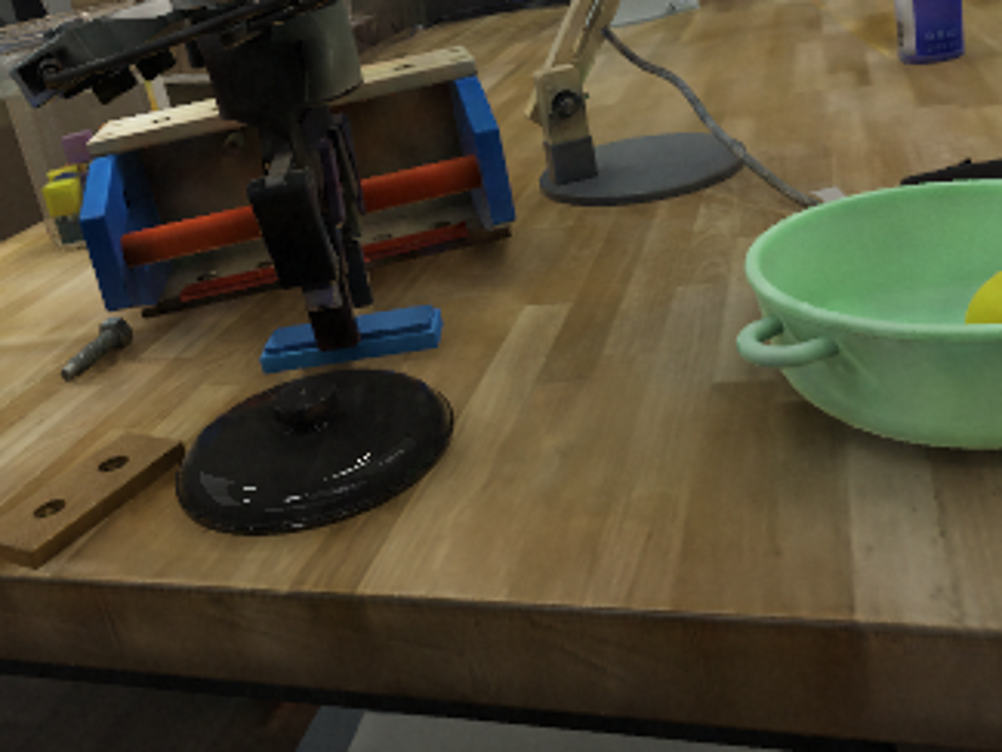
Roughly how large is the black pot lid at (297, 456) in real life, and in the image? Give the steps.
Physical size ≈ 12.2 cm
Edge pixels: (176, 497), (449, 406)
Size in pixels = sqrt((449 - 176)^2 + (497 - 406)^2) = 288 px
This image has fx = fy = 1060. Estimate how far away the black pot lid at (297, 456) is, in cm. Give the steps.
Depth = focal length * physical size / size in pixels = 1060 * 12.2 / 288 = 44.9 cm
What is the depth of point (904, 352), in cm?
35.4
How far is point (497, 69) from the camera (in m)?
1.32
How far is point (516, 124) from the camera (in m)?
1.01
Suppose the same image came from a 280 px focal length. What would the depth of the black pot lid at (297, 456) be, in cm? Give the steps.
Depth = focal length * physical size / size in pixels = 280 * 12.2 / 288 = 11.9 cm
